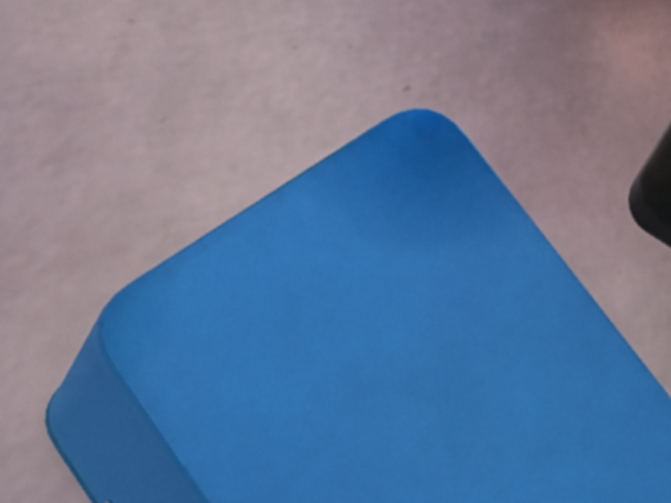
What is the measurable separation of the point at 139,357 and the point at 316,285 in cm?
8.6

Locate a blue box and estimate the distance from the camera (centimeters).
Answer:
(256, 407), 58.1 centimeters

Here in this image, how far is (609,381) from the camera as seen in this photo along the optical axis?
0.593m

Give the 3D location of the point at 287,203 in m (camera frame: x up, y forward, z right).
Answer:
(0.023, 0.610, -0.023)

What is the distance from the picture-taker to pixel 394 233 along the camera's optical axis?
60.8cm

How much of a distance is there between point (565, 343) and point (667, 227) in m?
0.214

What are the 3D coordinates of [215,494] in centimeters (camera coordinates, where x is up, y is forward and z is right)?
(-10.6, 57.1, -5.2)

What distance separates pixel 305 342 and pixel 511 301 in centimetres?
9.9

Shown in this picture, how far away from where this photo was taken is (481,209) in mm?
614

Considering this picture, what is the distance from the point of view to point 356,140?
0.623 metres

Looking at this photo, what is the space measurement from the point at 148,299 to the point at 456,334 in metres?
0.143

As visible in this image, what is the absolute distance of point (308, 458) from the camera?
1.890ft

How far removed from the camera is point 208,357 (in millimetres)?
587

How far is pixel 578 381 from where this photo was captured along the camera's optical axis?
59.2cm

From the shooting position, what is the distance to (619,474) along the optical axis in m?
0.581
